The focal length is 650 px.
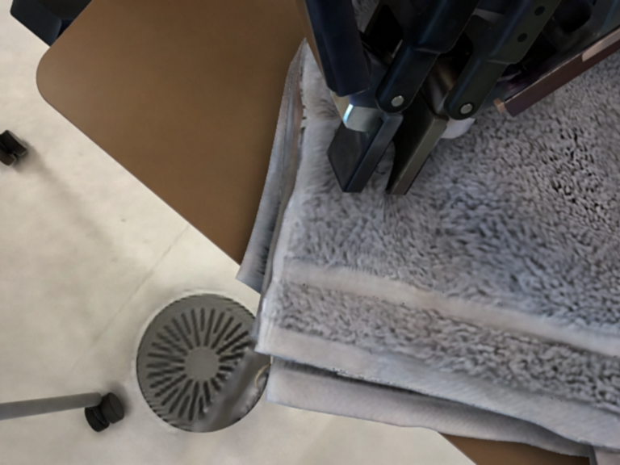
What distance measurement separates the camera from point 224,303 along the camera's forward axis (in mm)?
1122

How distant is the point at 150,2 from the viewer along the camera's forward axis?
11.96 inches

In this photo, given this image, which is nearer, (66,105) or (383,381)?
(383,381)

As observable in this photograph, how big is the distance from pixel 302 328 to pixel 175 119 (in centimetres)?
11.1

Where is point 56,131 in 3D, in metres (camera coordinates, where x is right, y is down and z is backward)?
(-0.470, -0.186, -1.211)

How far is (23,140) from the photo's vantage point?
1213 millimetres

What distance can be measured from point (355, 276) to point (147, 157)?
10.9 cm

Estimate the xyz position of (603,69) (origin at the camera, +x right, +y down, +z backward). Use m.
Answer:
(0.116, -0.064, -0.258)

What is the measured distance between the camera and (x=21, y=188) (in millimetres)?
1195

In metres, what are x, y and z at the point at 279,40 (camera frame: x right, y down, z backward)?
(-0.014, -0.086, -0.295)

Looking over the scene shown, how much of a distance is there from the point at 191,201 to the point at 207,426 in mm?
874

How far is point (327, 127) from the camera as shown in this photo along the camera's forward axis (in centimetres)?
24.3

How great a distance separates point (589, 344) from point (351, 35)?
5.62 inches

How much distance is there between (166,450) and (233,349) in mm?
197

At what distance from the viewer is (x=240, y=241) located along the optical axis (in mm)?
280

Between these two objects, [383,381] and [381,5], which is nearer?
[381,5]

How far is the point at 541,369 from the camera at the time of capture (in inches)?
9.34

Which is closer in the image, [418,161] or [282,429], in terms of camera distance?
[418,161]

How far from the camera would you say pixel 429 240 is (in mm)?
255

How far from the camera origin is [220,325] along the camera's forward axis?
1115mm

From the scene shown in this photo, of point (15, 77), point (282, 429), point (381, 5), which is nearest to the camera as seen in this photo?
point (381, 5)

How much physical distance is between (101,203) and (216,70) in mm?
943

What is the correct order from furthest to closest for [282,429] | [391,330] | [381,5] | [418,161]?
[282,429] → [391,330] → [418,161] → [381,5]
